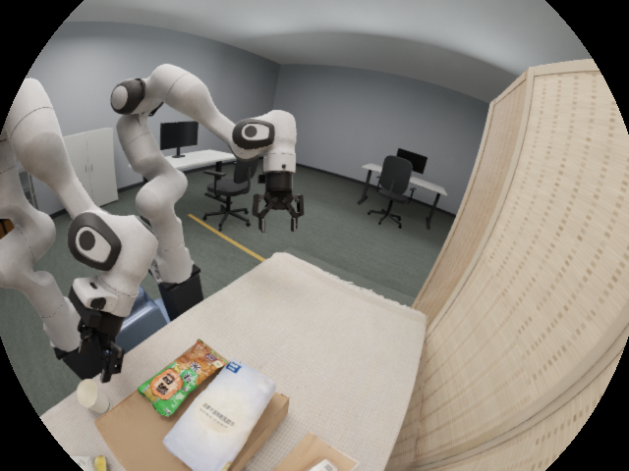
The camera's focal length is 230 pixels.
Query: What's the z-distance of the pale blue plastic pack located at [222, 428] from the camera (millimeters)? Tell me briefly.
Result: Depth: 223 millimetres.
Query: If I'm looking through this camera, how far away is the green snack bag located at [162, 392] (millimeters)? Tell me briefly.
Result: Roughly 292 millimetres from the viewpoint.
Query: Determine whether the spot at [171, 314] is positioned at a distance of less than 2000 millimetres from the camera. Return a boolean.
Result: true
